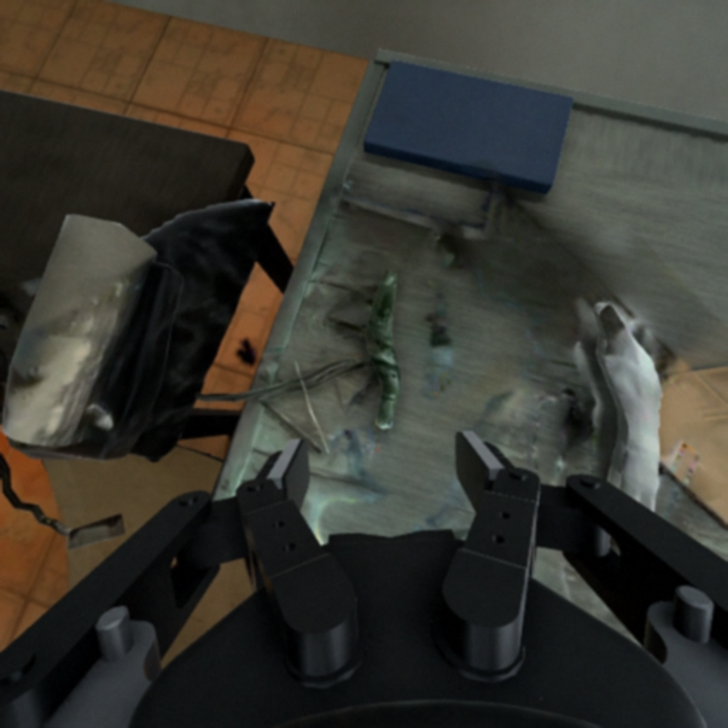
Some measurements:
Along the approach direction, how far must the gripper still advance to reach the dark blue rectangular slab @ (445,124)? Use inches.
Answer:
8.5 inches.
Along the approach direction, how far must the gripper still advance to reach the surface at (408,159)? Use inches.
Answer:
8.4 inches.
Along the approach direction, how far must the gripper still advance to reach the surface at (194,300)? Use inches.
Answer:
7.8 inches.
